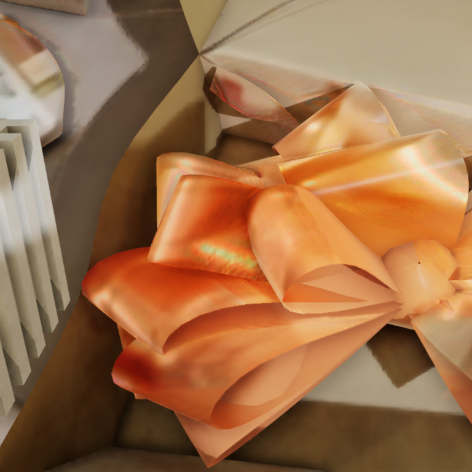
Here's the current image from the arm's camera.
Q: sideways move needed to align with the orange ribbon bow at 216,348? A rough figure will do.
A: left 2 centimetres
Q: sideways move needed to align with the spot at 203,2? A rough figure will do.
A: left 3 centimetres
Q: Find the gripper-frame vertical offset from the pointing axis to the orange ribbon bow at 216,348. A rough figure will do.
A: down 5 centimetres
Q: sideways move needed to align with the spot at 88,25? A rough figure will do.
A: left 7 centimetres
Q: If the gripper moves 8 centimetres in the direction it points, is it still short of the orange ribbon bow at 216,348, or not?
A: no
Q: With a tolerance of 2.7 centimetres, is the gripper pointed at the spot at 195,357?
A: no
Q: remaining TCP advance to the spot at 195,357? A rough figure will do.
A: 5 centimetres
